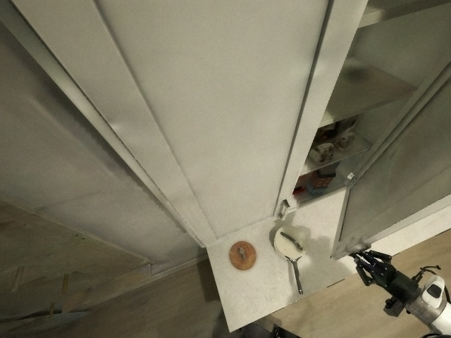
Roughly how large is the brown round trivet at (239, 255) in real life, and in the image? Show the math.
True size ~ 18.6 cm
Opposite edges: (229, 255), (256, 255)
Size in pixels = 256 - 229 = 27 px
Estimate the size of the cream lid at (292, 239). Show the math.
True size ~ 19.5 cm
Opposite edges: (281, 252), (301, 231)
Size in pixels = sqrt((301 - 281)**2 + (252 - 231)**2) = 29 px
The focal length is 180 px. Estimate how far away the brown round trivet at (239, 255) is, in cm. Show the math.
Distance from the camera = focal length * true size / size in pixels = 180 * 18.6 / 27 = 124.0 cm
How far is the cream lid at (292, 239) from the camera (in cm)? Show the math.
Distance from the camera = focal length * true size / size in pixels = 180 * 19.5 / 29 = 121.0 cm
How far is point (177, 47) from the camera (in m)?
0.215
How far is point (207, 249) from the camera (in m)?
1.305
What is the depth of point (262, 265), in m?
1.211
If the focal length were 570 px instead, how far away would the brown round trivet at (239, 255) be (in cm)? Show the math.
Distance from the camera = focal length * true size / size in pixels = 570 * 18.6 / 27 = 392.7 cm
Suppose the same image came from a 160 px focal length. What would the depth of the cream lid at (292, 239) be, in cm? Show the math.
Distance from the camera = focal length * true size / size in pixels = 160 * 19.5 / 29 = 107.6 cm
